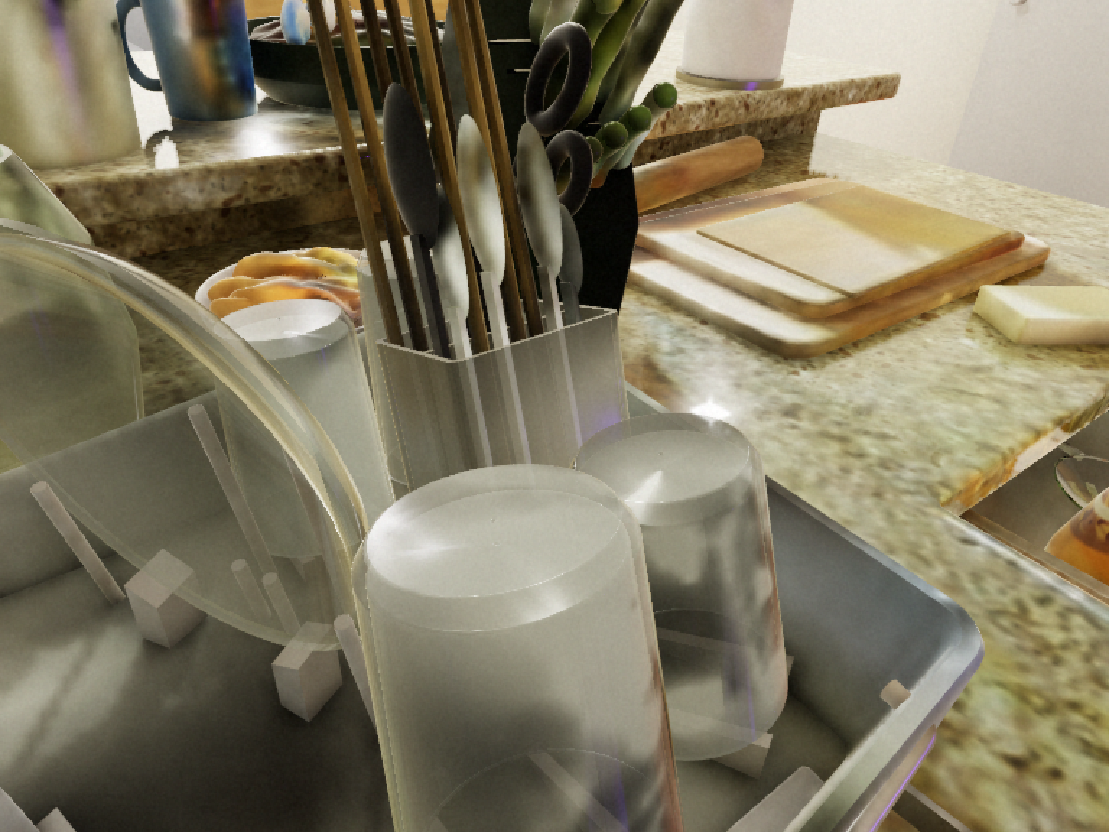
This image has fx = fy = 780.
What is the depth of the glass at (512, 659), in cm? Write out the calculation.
True size ~ 7.1 cm
Opposite edges: (368, 681), (656, 638)
Apparent size = sqrt((656 - 368)**2 + (681 - 638)**2) = 291 px
Distance = focal length * true size / apparent size = 780 * 7.1 / 291 = 19.0 cm
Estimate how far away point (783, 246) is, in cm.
71.5
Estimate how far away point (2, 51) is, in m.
0.531
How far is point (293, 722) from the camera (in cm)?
29.1
